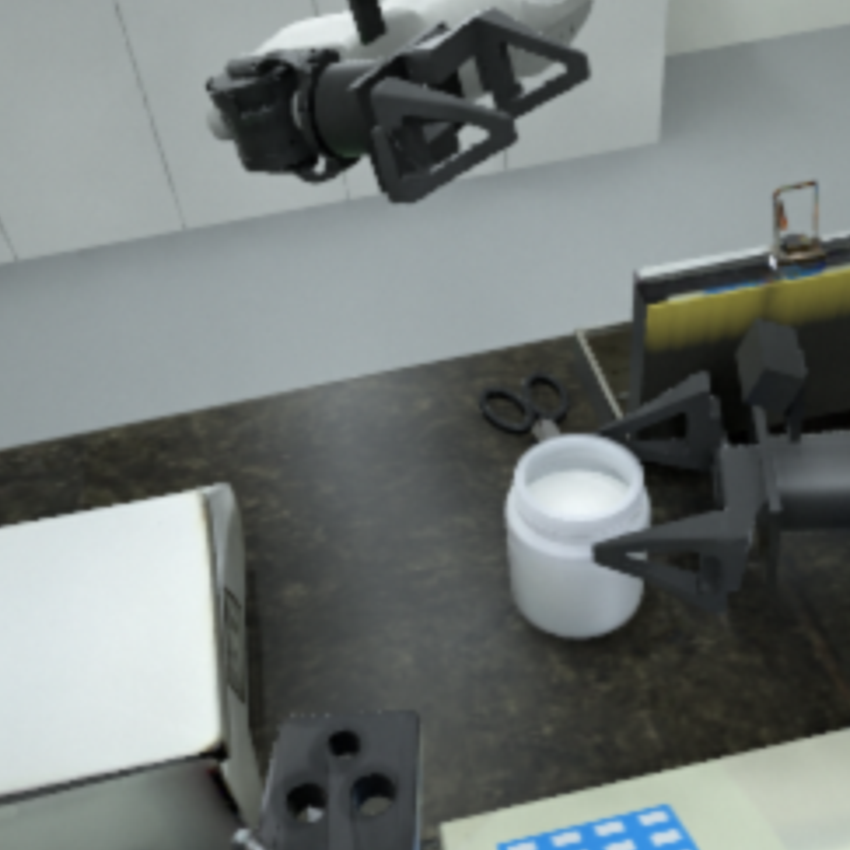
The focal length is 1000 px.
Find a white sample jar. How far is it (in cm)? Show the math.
Location: (578, 480)
Endpoints: (578, 433), (578, 635)
Size in pixels = 635 − 433 = 202 px
Real size ≈ 12.7 cm
Depth = focal length × real size / size in pixels = 1000 × 12.7 / 202 = 62.9 cm
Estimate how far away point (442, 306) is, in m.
2.486
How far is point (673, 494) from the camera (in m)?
0.723
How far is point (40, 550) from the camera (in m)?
0.583
